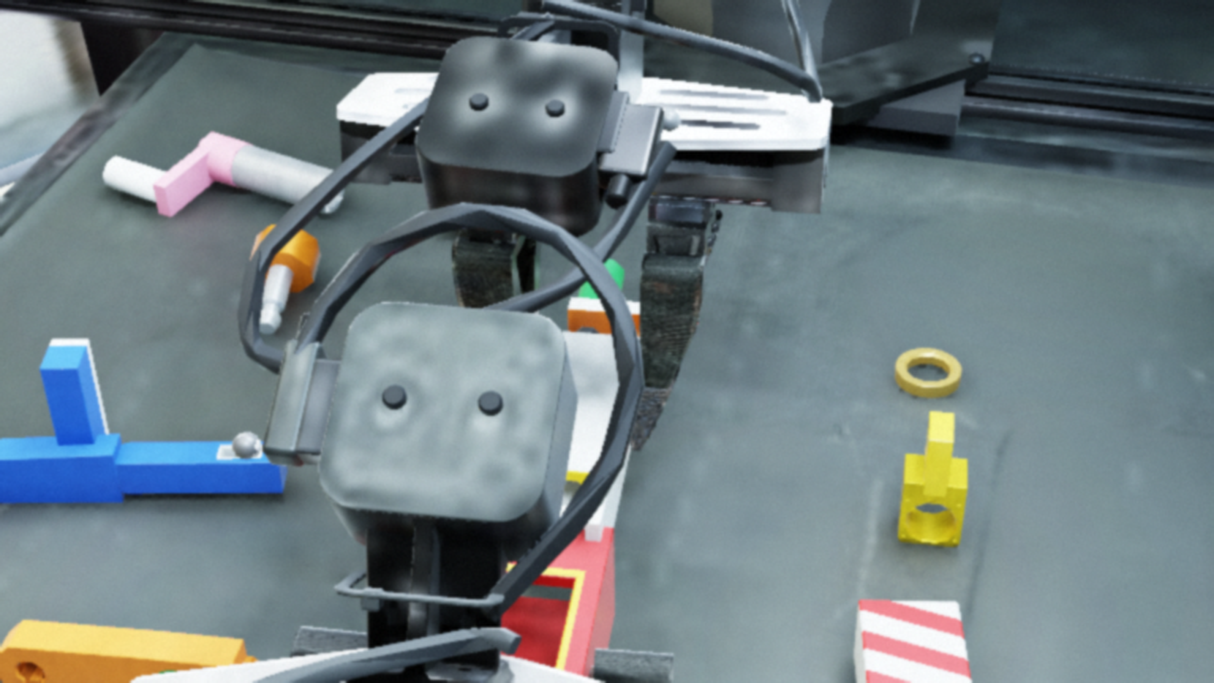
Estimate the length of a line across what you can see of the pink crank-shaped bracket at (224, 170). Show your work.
Actual size ≈ 9.2 cm
Edges: (104, 183), (306, 162)
Size in pixels = √((306 − 104)² + (183 − 162)²) = 203 px
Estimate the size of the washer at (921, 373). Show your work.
Actual size ≈ 2.5 cm
Edges: (894, 373), (960, 373)
Size in pixels = 960 − 894 = 66 px
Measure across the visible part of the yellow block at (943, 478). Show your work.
Actual size ≈ 2.1 cm
Edges: (902, 475), (967, 481)
Size in pixels = √((967 − 902)² + (481 − 475)²) = 65 px
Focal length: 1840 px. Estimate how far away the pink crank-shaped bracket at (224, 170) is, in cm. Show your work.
Depth = focal length × actual size ÷ size in pixels = 1840 × 9.2 ÷ 203 = 83.4 cm
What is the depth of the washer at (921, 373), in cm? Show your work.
Depth = focal length × actual size ÷ size in pixels = 1840 × 2.5 ÷ 66 = 69.7 cm
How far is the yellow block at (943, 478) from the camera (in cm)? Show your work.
Depth = focal length × actual size ÷ size in pixels = 1840 × 2.1 ÷ 65 = 59.4 cm
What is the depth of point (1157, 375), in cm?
70.8
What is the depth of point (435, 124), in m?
0.472
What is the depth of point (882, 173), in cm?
83.1
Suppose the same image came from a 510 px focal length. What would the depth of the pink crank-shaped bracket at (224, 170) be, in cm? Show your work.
Depth = focal length × actual size ÷ size in pixels = 510 × 9.2 ÷ 203 = 23.1 cm
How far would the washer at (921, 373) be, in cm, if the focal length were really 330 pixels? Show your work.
Depth = focal length × actual size ÷ size in pixels = 330 × 2.5 ÷ 66 = 12.5 cm
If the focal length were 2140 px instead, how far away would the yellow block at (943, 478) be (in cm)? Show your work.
Depth = focal length × actual size ÷ size in pixels = 2140 × 2.1 ÷ 65 = 69.1 cm
